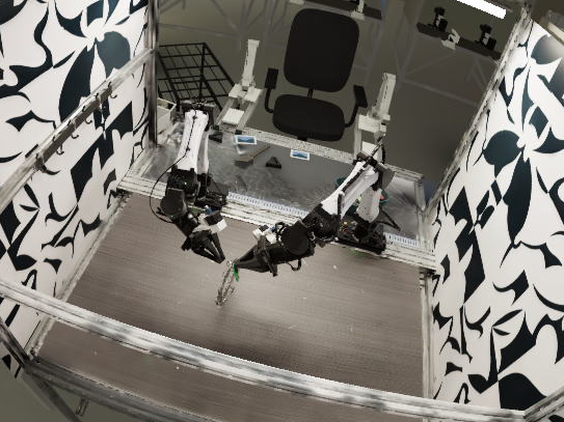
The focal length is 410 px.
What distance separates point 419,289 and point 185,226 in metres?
0.844

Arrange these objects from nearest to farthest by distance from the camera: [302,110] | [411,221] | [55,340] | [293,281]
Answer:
1. [55,340]
2. [293,281]
3. [411,221]
4. [302,110]

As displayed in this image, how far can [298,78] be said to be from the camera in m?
2.718

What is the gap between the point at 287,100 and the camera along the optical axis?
2752 mm

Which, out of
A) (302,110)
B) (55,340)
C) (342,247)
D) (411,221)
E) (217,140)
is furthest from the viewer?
(302,110)

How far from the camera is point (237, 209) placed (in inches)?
59.37

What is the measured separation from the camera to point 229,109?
6.339 ft

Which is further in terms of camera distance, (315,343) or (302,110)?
(302,110)

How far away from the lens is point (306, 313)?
1.231 metres

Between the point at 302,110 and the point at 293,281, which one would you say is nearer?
the point at 293,281

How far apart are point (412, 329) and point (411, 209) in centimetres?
59.4

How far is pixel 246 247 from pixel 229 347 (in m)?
0.384

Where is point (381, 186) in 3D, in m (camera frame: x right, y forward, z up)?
(0.281, 1.129, 0.071)

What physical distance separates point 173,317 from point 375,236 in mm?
779

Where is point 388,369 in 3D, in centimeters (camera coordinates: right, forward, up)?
(32.1, 113.1, -47.2)

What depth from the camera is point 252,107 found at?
6.542ft

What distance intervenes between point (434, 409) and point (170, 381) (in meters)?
0.678

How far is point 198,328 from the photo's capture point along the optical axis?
1.128 meters

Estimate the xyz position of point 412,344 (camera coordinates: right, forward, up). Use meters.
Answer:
(0.418, 1.208, -0.423)

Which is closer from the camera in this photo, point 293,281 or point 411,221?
point 293,281

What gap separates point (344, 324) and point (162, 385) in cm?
57.5

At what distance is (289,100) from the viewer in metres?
2.757

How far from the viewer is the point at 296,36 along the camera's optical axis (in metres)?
2.552
